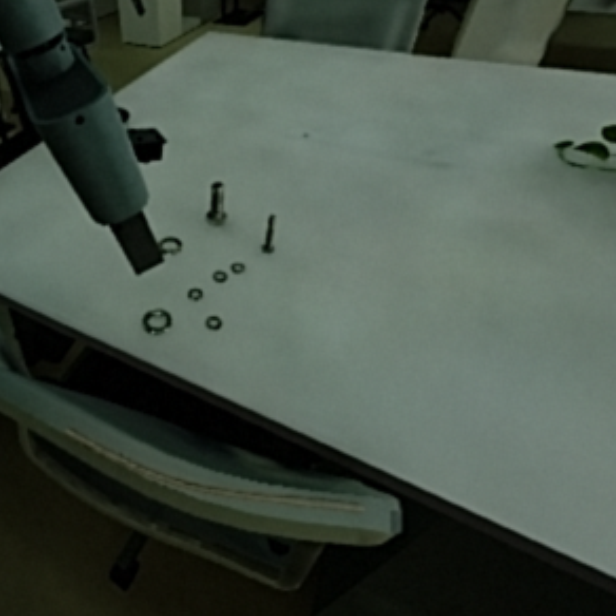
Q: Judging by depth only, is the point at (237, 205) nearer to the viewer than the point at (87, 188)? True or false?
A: false
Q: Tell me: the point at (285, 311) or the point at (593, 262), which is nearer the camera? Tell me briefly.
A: The point at (285, 311), it seems.
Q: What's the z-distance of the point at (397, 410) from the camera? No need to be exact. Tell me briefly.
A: It's about 47 cm away.
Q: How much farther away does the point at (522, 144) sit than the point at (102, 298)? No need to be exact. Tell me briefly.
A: Approximately 43 cm.
